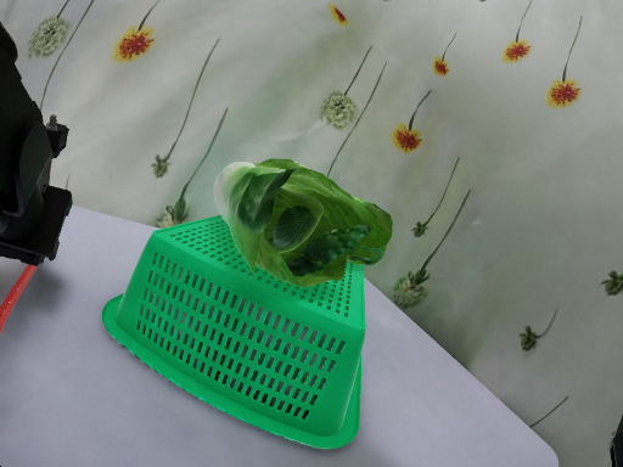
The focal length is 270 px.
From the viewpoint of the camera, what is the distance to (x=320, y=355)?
0.582 feet

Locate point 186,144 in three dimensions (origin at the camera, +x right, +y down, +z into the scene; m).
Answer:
(-0.211, -0.151, 0.404)

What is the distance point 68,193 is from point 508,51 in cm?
75.4

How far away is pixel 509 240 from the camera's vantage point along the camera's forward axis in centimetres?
36.5

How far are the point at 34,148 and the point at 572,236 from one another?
58.9 centimetres

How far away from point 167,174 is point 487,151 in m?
0.592

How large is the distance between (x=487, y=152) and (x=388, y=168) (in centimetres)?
23.2

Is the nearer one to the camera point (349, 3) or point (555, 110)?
point (555, 110)

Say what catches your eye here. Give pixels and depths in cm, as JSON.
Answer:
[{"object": "green plastic basket", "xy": [202, 249], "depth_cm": 21.0}]

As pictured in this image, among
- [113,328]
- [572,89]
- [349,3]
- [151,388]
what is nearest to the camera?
[151,388]

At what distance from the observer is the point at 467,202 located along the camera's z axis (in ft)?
1.466

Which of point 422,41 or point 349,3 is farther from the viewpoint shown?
point 422,41

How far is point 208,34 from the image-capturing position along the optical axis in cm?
32.9

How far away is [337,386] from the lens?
6.92 inches

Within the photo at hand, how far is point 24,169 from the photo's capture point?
92 millimetres

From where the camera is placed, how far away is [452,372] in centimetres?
33.4

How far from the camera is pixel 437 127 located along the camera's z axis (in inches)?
20.89

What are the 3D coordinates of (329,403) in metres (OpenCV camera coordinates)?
(0.013, 0.129, 0.176)
